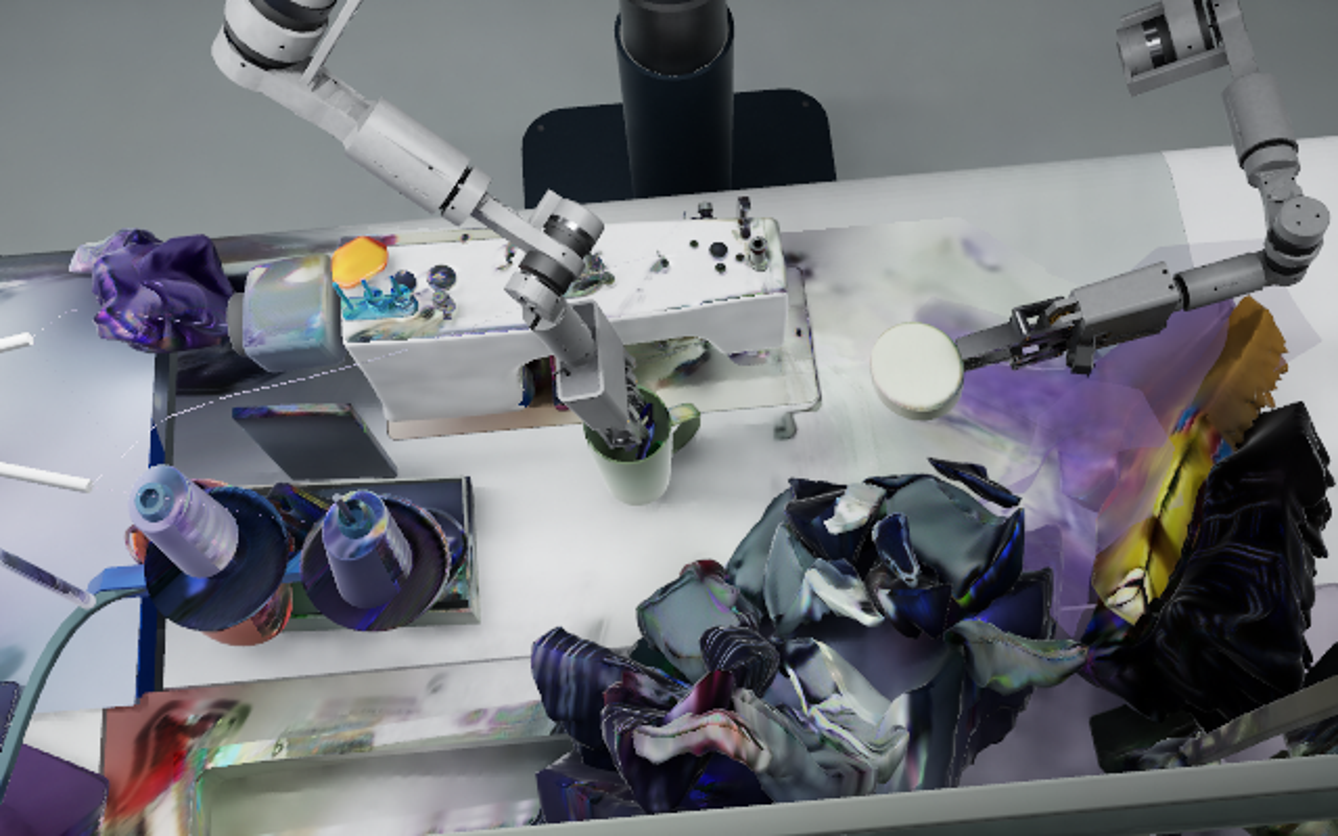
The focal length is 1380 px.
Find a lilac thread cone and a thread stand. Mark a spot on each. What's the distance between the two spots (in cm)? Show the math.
Lilac thread cone: at (203, 527), depth ≈ 118.0 cm
Thread stand: at (191, 609), depth ≈ 125.5 cm
Gap in the image plane ≈ 8.8 cm
Depth gap = 125.5 - 118.0 = 7.5 cm
Distance = sqrt(gap in the image plane^2 + depth gap^2) = sqrt(8.8^2 + 7.5^2) = 11.6 cm
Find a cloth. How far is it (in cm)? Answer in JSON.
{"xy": [1142, 565], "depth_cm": 140.4}
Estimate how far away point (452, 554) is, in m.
1.552
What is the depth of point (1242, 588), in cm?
134.2
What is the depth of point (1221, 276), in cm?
136.8
